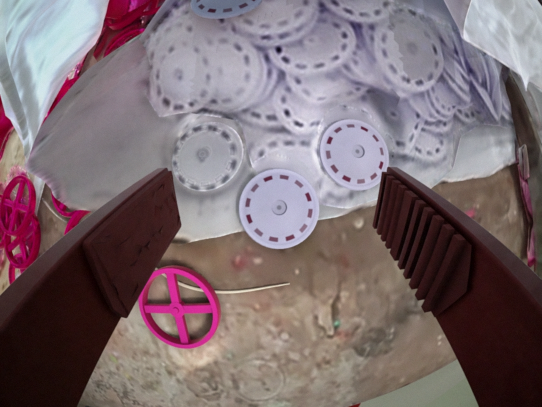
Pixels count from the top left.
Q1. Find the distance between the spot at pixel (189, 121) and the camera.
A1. I'd estimate 17.0 cm.

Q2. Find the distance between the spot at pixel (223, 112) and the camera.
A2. I'd estimate 16.5 cm.

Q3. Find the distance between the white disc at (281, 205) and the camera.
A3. I'd estimate 15.2 cm.

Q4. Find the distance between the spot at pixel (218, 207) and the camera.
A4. I'd estimate 15.8 cm.

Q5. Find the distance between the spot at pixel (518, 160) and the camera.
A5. I'd estimate 15.9 cm.

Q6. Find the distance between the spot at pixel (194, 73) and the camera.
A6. I'd estimate 14.1 cm.

